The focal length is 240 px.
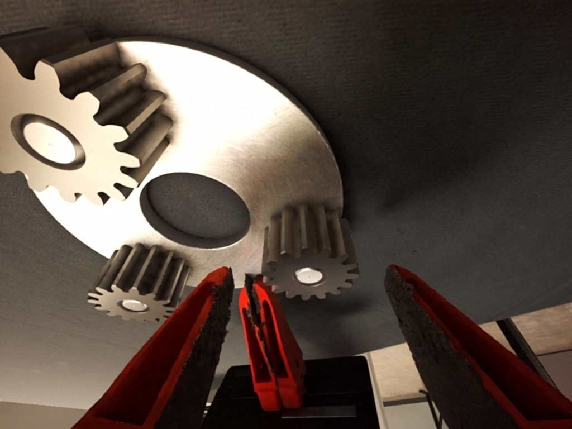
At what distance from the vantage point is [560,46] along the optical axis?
7.4 centimetres

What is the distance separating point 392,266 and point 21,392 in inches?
28.44

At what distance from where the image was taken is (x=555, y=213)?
0.12 m

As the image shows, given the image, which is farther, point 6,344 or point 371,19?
point 6,344

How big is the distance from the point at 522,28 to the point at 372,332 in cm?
24.1

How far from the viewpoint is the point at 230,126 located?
8.3cm

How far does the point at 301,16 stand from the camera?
0.226 feet

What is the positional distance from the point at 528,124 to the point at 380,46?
0.221 ft

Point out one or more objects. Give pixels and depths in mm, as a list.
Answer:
- silver gear (147,279): 121 mm

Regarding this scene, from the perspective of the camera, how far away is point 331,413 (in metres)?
0.14

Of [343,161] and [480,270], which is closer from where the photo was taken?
[343,161]

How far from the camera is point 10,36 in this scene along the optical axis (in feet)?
0.18

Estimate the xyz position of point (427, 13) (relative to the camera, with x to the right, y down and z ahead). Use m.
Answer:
(0.040, -0.057, 0.068)

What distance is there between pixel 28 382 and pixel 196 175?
0.57 metres

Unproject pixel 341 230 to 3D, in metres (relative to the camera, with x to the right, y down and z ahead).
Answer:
(0.023, 0.007, 0.100)

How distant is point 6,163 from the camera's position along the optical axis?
0.06 m

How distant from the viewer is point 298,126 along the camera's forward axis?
83mm

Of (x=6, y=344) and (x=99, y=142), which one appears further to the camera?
(x=6, y=344)
